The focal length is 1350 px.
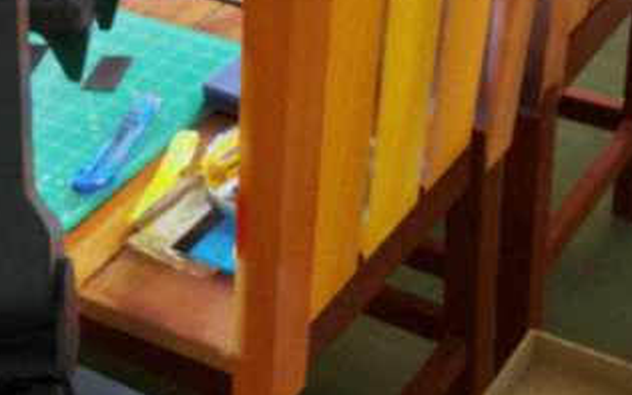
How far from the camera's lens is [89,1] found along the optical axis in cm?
106.0

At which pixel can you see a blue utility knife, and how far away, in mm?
[99,177], 1059 mm

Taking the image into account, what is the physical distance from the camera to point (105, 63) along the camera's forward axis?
1216 millimetres

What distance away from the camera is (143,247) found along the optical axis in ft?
3.292

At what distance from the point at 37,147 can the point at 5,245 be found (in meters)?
0.345

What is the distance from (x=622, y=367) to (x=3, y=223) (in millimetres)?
516

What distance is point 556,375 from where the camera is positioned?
3.578ft

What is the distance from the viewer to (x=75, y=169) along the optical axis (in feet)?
3.570

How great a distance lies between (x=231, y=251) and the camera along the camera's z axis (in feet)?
3.238

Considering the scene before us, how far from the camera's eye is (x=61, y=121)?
1146mm

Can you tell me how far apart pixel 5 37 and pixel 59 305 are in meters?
0.162

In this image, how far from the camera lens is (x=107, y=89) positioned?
1.180 metres

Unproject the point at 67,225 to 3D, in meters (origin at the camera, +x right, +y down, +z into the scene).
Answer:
(-0.191, 0.022, 1.028)

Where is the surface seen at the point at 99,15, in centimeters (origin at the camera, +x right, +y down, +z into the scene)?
(-19.4, -16.3, 119.3)
